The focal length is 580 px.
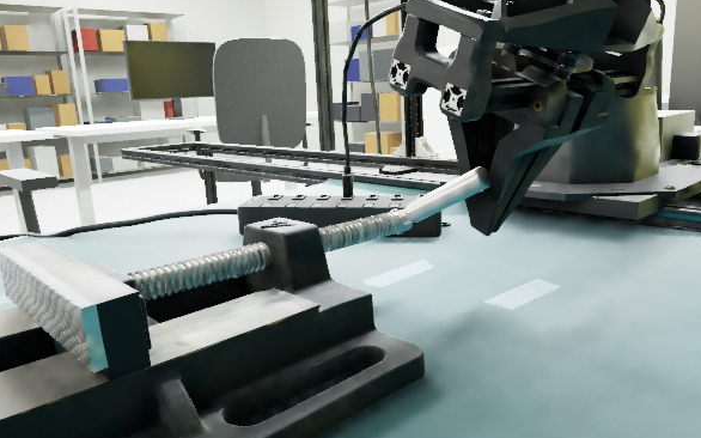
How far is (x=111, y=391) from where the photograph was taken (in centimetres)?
17.6

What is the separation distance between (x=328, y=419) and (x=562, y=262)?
22.7cm

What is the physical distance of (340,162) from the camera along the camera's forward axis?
958 mm

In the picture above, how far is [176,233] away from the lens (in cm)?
49.7

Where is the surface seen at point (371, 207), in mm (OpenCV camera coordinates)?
(16, -9, 446)

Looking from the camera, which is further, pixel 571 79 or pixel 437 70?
pixel 571 79

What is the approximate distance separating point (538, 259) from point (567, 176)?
5.06 inches

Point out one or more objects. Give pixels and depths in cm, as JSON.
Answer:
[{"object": "black usb cable", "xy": [376, 17], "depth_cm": 39.0}, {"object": "bench vise", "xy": [12, 391], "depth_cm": 17.1}]

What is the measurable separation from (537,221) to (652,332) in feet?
0.734

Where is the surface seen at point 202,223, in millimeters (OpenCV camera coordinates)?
(-136, 4, 535)

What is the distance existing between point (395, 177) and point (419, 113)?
224 mm

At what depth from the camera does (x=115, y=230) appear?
1.716 ft

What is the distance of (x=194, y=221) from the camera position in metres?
0.542

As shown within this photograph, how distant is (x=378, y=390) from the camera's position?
0.690 ft

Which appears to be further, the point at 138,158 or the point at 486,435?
the point at 138,158

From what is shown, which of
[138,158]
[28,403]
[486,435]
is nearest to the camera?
[28,403]

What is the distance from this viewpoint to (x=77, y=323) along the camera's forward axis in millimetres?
171

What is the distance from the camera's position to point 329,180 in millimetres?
730
